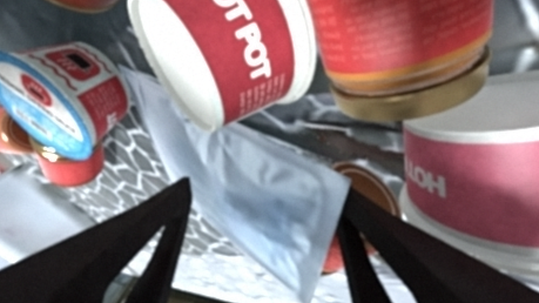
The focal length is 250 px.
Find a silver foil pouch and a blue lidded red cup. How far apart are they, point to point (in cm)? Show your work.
Silver foil pouch: pixel (228, 163), depth ≈ 13.0 cm
Blue lidded red cup: pixel (59, 96), depth ≈ 14.4 cm
Gap across the image ≈ 10.5 cm
Depth gap = 14.4 - 13.0 = 1.4 cm
Distance = √(gap across the image² + depth gap²) = √(10.5² + 1.4²) = 10.6 cm
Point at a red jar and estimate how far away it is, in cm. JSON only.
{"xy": [382, 18], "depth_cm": 6.2}
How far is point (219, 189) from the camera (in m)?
0.14
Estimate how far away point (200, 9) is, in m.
0.07
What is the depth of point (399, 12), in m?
0.06
